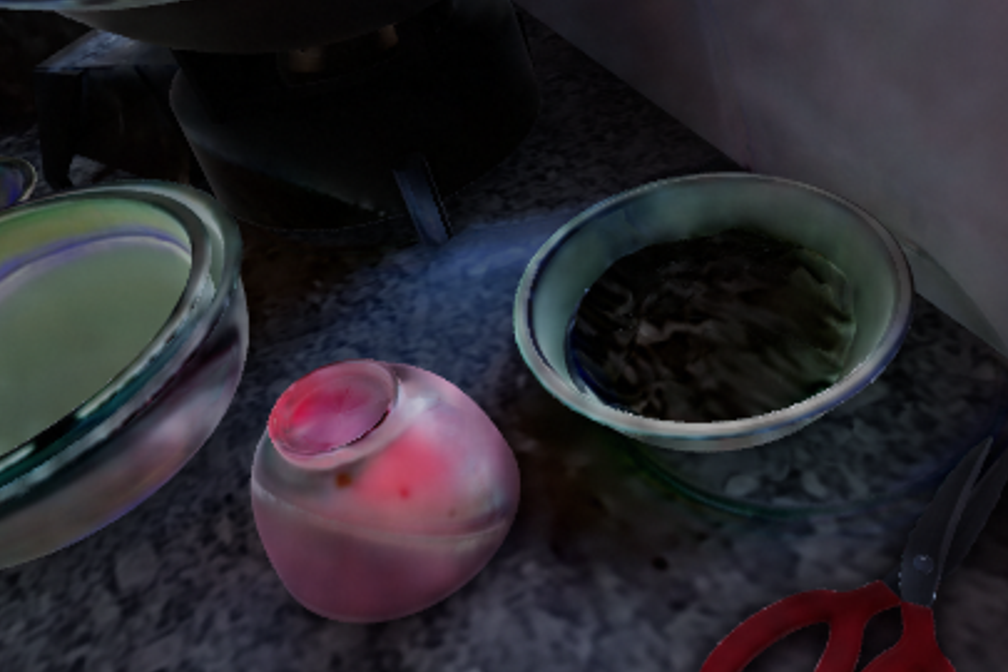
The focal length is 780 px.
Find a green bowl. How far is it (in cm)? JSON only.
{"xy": [598, 235], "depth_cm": 43.0}
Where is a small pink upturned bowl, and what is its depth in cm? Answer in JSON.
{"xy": [401, 536], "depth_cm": 31.8}
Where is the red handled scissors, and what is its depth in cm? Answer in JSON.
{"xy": [854, 608], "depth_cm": 30.1}
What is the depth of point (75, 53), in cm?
58.8
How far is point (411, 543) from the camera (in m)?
0.321
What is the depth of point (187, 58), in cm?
45.0
